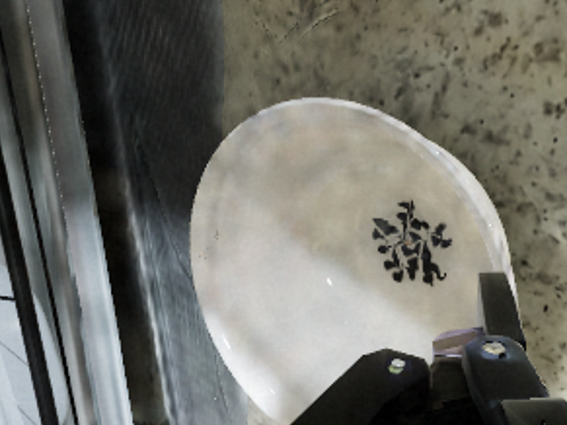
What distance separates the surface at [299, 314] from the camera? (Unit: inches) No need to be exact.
Around 12 in.
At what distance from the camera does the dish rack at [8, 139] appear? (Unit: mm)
I'd say 408 mm.
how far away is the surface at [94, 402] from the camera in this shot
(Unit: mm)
421 mm or so.
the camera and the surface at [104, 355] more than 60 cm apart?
No.
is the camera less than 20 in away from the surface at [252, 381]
Yes.
